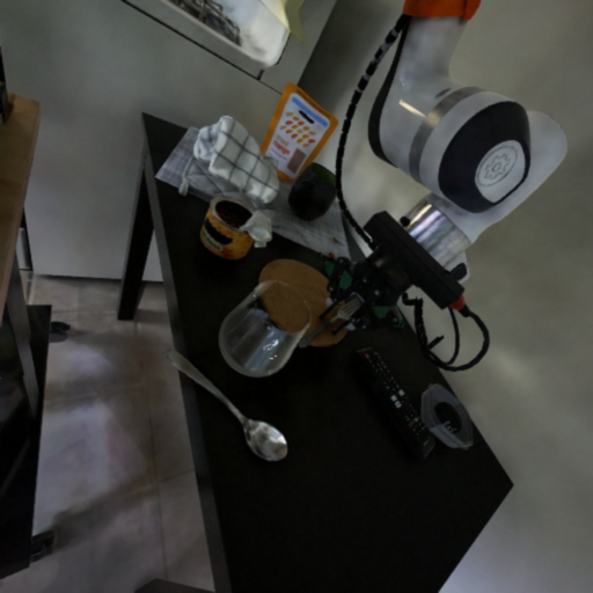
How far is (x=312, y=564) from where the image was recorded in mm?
258

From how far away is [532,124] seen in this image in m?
0.264

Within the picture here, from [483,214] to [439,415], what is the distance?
0.317 metres

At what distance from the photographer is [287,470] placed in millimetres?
298

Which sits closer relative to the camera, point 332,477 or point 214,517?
point 214,517

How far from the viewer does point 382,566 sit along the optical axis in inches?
11.35

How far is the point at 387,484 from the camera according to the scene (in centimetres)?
35.0

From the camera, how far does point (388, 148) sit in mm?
327

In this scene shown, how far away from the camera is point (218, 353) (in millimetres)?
339

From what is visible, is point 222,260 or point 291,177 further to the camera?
point 291,177

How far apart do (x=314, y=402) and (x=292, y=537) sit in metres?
0.141

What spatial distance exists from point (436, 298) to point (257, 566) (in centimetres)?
30.4

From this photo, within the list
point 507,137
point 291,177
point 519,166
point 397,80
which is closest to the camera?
point 507,137

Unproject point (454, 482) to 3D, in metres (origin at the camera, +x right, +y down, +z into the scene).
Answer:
(0.237, 0.279, 0.411)

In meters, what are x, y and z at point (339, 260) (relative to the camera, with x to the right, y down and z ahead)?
(0.067, -0.056, 0.424)

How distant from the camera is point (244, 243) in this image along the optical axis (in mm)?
436

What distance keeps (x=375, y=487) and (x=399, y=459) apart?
6.4cm
